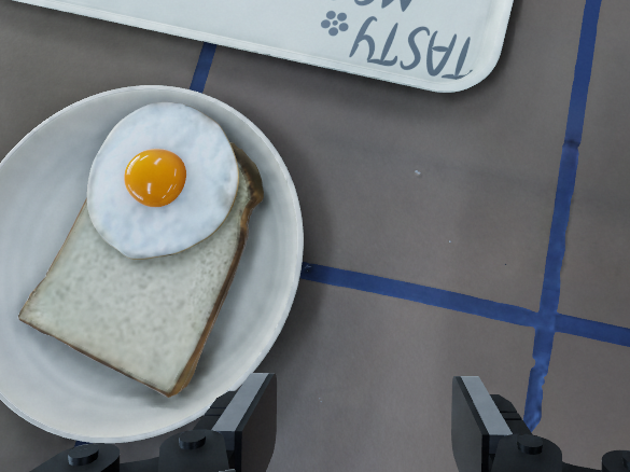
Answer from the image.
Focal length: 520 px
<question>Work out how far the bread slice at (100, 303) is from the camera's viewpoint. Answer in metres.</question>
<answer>0.315m.</answer>
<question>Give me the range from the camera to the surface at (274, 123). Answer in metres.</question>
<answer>0.334m.</answer>
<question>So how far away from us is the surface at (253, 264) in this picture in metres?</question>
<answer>0.317m.</answer>
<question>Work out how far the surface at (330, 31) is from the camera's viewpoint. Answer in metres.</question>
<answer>0.333m.</answer>
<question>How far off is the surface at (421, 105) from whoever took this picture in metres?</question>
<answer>0.317m.</answer>
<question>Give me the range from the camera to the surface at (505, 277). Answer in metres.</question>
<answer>0.291m.</answer>
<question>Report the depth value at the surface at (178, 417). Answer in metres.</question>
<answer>0.288m.</answer>
